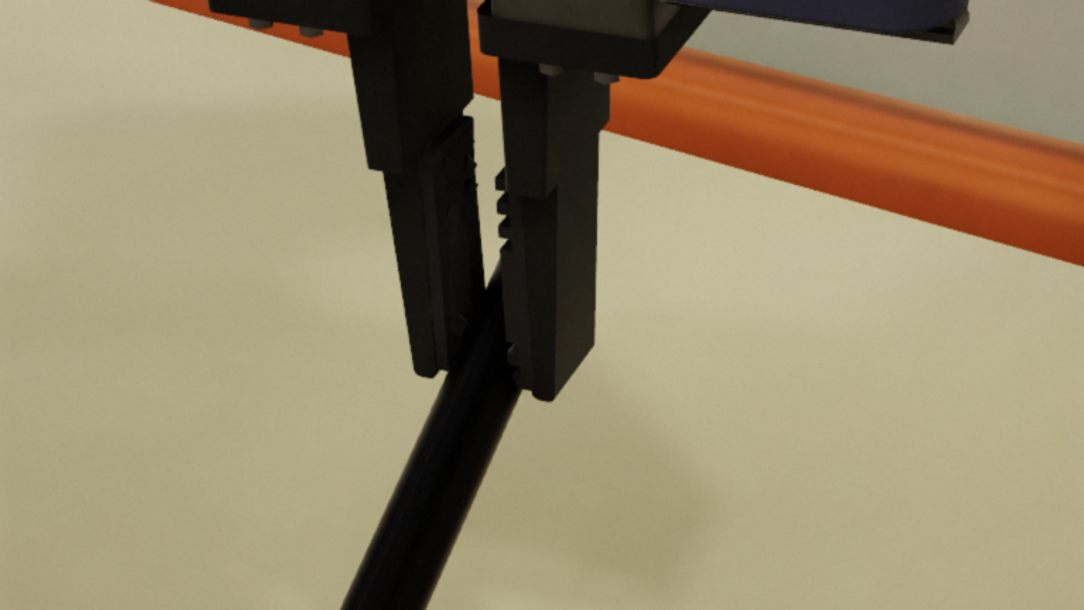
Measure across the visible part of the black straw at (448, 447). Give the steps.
Physical size ~ 1.1 cm
Edge pixels: (419, 434), (488, 465)
Size in pixels = sqrt((488 - 419)**2 + (465 - 434)**2) = 76 px
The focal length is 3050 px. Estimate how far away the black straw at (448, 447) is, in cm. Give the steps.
Distance = focal length * physical size / size in pixels = 3050 * 1.1 / 76 = 44.1 cm
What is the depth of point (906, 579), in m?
0.576
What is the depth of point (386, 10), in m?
0.422
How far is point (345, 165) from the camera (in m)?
0.787
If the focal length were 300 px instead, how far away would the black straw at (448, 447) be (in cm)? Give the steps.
Distance = focal length * physical size / size in pixels = 300 * 1.1 / 76 = 4.3 cm
